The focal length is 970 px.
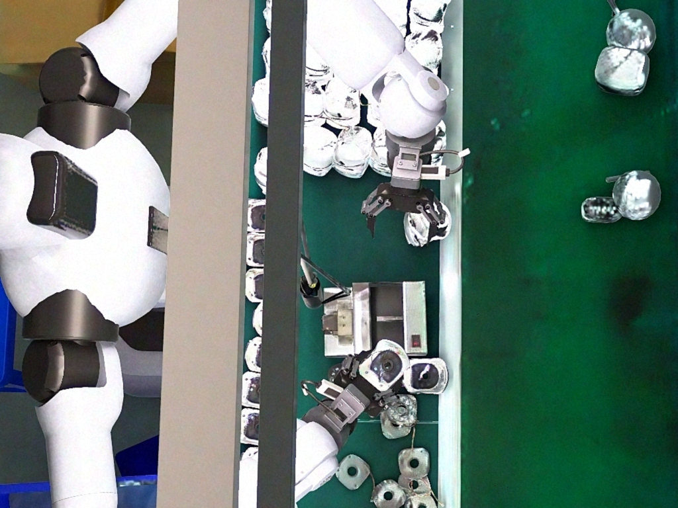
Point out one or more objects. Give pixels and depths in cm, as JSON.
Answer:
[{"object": "white rounded shell", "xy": [359, 139], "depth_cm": 183.3}, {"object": "silver ring plate", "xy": [391, 415], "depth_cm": 185.4}]

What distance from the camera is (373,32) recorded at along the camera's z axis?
1.362 metres

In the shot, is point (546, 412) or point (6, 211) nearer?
point (6, 211)

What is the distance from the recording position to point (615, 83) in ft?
6.090

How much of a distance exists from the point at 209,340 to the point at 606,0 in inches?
54.05

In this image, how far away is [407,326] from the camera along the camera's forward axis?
1.738 meters

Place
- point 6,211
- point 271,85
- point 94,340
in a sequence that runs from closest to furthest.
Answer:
point 271,85 < point 6,211 < point 94,340

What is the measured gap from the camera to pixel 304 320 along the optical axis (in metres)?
1.901

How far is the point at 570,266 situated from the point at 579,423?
29.9cm

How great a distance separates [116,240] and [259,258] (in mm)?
565

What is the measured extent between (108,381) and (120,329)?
955 millimetres

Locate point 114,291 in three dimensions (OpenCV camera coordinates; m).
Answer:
(-0.317, 0.053, 1.376)

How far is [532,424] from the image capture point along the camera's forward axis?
6.059 feet

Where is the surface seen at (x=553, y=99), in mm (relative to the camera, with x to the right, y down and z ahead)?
(425, -306, 1927)

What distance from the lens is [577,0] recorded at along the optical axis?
1.951 metres

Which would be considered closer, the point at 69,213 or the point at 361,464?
the point at 69,213

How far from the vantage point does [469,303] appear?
1.885 m

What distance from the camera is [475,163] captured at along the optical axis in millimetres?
1920
